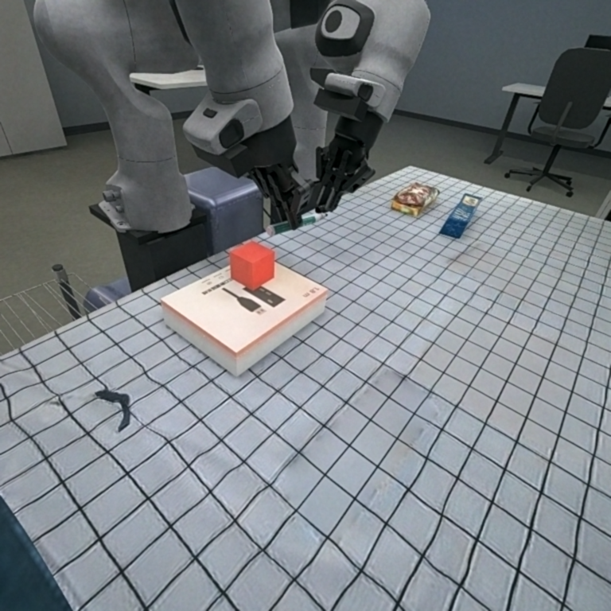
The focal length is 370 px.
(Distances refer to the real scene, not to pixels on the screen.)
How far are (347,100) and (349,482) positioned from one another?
532 millimetres

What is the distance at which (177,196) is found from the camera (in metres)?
0.769

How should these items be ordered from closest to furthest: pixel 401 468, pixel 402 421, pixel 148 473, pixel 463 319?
pixel 148 473
pixel 401 468
pixel 402 421
pixel 463 319

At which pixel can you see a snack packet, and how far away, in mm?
(413,197), 966 mm

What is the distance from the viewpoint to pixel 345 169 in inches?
25.45

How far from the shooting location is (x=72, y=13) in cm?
54.3

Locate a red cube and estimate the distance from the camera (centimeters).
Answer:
(249, 258), 54.7 centimeters

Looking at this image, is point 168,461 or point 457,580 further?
point 168,461

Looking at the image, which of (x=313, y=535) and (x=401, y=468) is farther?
(x=401, y=468)

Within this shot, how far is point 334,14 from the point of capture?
0.589m

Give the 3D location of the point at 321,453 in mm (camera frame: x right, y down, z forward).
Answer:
(18, 167, 417)

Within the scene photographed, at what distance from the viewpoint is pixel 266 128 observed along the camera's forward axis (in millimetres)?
416

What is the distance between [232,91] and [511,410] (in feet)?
1.679

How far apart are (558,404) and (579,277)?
416mm

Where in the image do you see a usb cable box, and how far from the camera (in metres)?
[201, 340], 0.510 metres

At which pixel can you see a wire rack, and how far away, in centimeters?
[64,284], 91.2 centimeters

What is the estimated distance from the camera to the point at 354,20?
57.3cm

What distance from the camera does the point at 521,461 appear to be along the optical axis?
0.428 m

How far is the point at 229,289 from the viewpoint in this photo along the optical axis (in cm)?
56.7

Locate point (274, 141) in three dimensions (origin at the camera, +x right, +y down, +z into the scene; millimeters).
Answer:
(-37, -195, 436)

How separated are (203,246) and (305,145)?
429mm

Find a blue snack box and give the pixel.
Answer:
(468,206)
